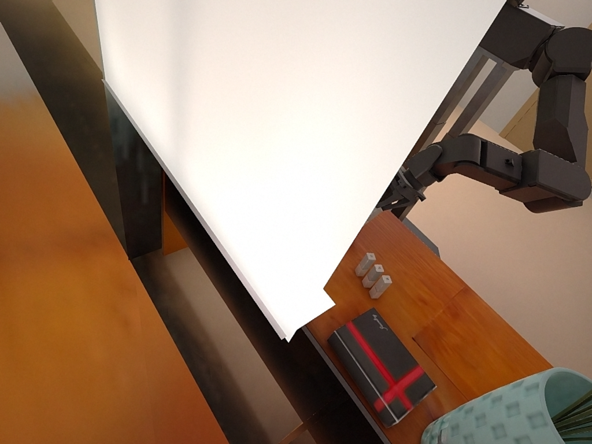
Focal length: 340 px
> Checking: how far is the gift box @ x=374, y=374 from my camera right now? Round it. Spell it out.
Seventy centimetres
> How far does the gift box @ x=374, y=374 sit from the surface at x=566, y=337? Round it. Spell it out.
One hundred ninety-eight centimetres
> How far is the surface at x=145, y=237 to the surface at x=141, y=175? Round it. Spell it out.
Thirty-eight centimetres
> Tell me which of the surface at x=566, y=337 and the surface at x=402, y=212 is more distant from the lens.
The surface at x=566, y=337
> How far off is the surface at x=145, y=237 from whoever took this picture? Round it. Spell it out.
One hundred fifty-four centimetres
